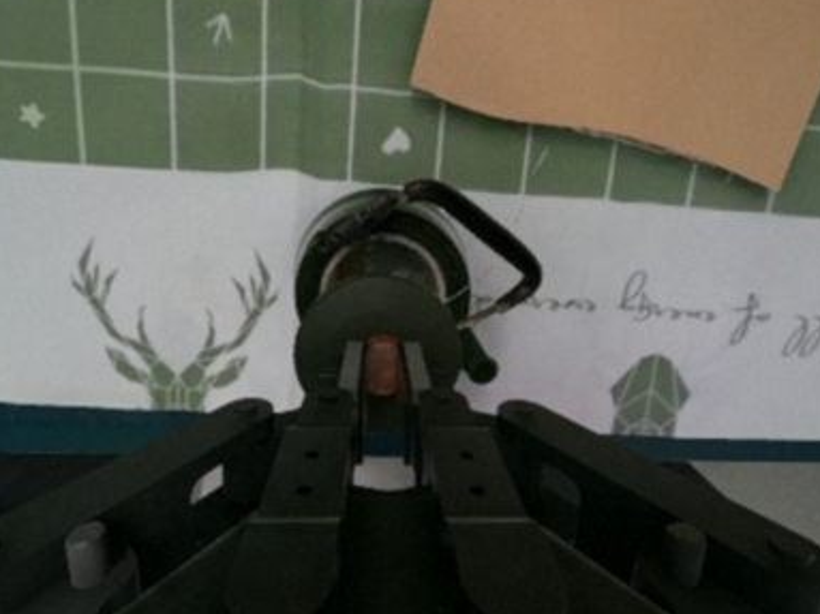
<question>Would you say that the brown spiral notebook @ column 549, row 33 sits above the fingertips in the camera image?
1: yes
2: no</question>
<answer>1: yes</answer>
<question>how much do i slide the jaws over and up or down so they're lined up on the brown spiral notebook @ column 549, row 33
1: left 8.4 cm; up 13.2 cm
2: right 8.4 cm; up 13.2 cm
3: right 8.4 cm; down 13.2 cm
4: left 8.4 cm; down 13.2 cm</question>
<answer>2: right 8.4 cm; up 13.2 cm</answer>
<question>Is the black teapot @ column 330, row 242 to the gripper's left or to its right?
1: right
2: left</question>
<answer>2: left</answer>
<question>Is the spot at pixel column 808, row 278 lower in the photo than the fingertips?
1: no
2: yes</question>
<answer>1: no</answer>
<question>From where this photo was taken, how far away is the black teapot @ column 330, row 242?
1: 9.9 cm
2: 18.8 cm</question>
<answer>2: 18.8 cm</answer>
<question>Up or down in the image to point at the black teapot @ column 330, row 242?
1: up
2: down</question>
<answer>1: up</answer>
